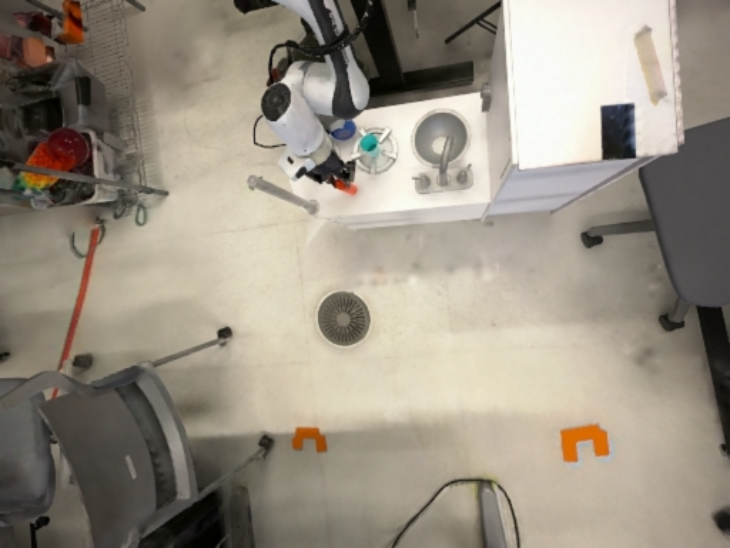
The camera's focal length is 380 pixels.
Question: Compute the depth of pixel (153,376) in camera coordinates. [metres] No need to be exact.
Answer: 1.30 m

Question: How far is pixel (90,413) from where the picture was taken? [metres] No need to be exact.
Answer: 1.08 m

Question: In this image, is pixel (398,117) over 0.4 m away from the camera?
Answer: yes

